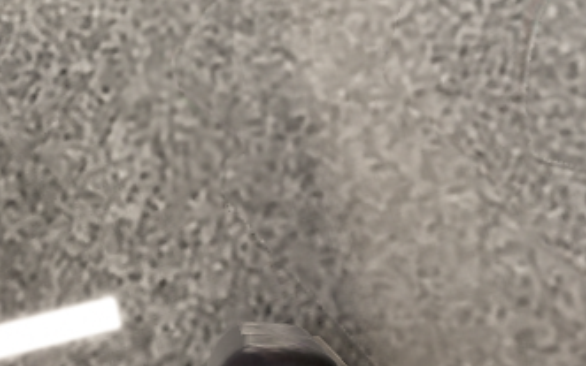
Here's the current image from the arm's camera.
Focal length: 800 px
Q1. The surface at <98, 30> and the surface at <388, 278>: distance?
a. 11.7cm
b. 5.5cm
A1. a

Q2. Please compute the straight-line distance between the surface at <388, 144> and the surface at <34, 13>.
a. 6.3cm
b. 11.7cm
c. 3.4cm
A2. b

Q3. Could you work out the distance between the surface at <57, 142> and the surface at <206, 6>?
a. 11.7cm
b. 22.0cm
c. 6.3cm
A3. c

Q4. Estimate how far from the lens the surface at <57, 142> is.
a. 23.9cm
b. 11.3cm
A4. a

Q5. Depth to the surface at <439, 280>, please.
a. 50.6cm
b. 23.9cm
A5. b

